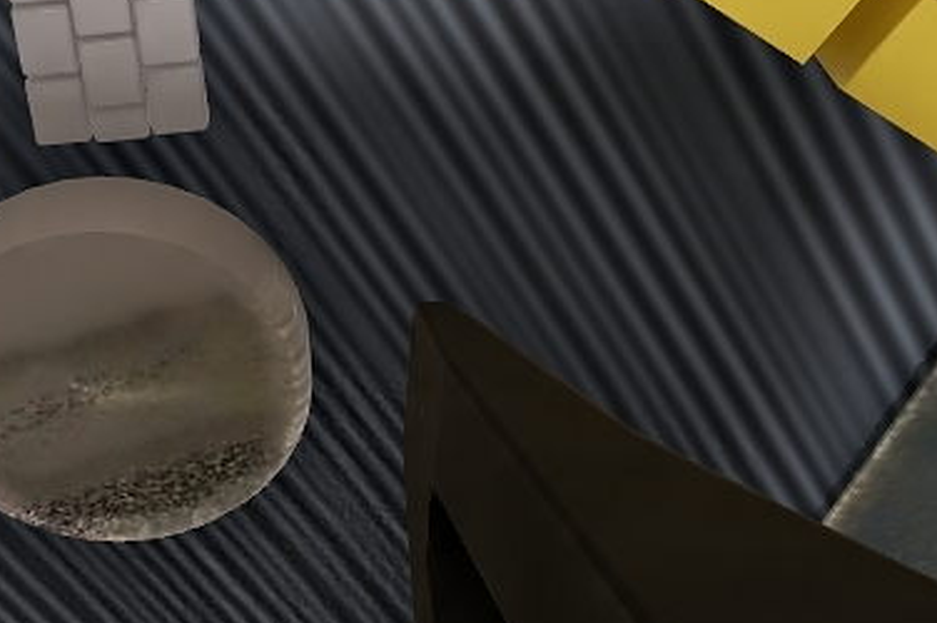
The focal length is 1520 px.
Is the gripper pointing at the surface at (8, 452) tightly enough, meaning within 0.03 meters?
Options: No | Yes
Yes
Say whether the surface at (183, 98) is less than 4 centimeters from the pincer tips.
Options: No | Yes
Yes
